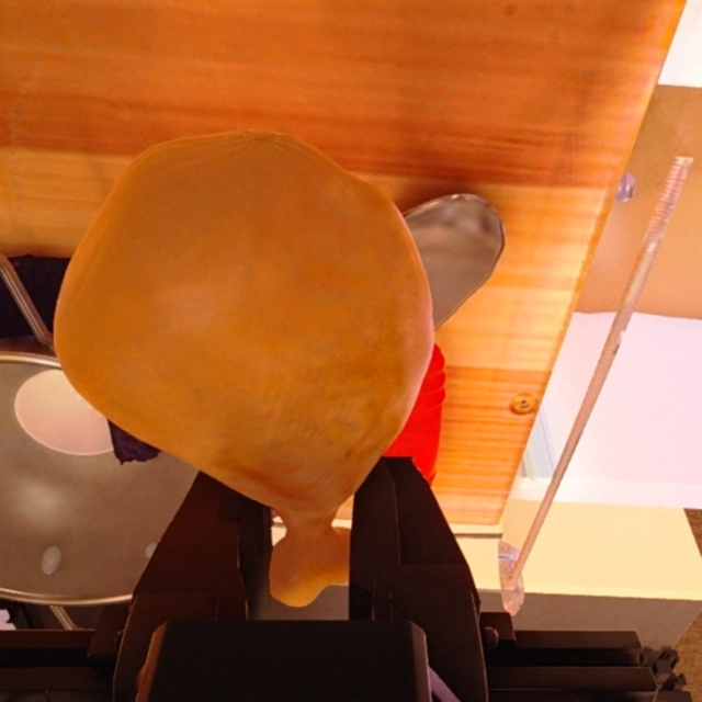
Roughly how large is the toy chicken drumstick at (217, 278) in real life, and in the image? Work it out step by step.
Actual size ≈ 5.3 cm
Edge pixels: (119, 176), (383, 452)
Size in the image = √((383 - 119)² + (452 - 176)²) = 382 px
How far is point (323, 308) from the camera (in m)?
0.093
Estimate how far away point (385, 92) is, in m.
0.168
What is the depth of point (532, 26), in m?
0.159
